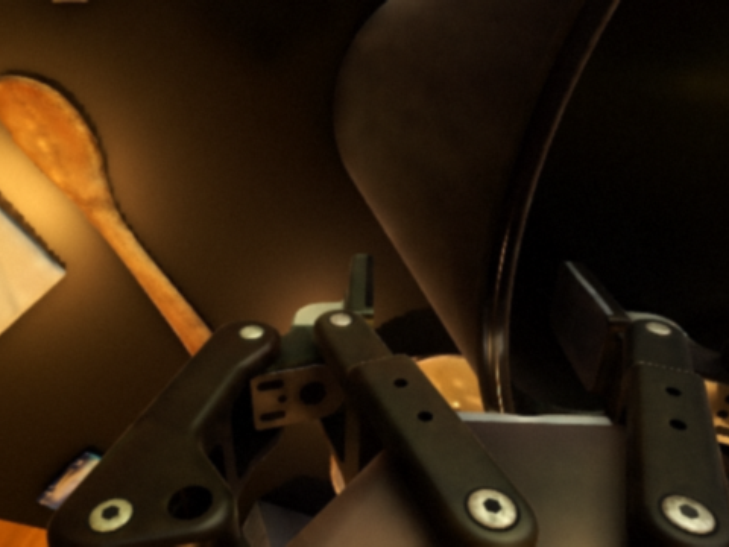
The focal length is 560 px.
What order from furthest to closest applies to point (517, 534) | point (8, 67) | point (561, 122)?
point (561, 122), point (8, 67), point (517, 534)

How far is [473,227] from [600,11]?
0.06m

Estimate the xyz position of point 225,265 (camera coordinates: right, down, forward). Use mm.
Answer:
(-100, -6, 401)

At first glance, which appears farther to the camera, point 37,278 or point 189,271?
point 189,271

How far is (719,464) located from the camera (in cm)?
8.0

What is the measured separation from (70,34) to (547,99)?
29.3 cm

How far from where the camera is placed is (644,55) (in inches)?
13.73

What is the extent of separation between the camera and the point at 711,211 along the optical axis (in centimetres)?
33.8

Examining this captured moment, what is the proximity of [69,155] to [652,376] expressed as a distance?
331mm

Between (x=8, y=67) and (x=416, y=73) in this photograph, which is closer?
(x=416, y=73)

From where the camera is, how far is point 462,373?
49.6 cm

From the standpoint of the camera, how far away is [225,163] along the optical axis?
1.222ft

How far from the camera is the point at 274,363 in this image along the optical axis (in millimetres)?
115

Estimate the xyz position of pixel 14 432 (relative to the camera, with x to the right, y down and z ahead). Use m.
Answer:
(-0.246, 0.112, 0.388)

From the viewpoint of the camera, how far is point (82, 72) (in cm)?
32.0

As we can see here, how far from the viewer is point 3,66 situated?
30.4 cm

